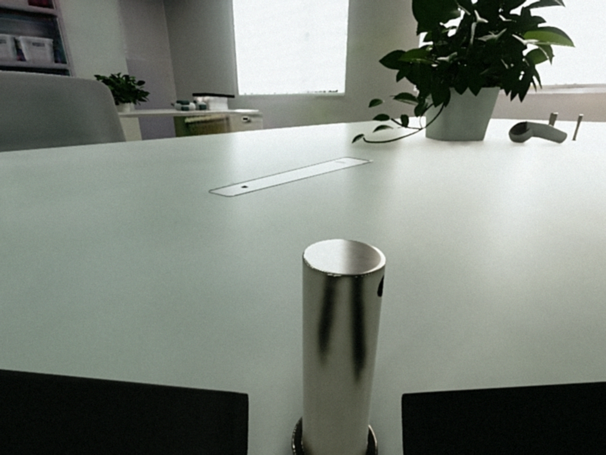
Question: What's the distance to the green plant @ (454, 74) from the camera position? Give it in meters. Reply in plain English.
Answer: Somewhere near 0.723 m.

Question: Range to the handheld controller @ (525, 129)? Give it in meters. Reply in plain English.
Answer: Roughly 0.770 m.

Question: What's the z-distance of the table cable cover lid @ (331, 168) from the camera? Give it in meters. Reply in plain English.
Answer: Maybe 0.489 m.

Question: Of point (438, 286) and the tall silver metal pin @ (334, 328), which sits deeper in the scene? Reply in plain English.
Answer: Point (438, 286) lies farther out.

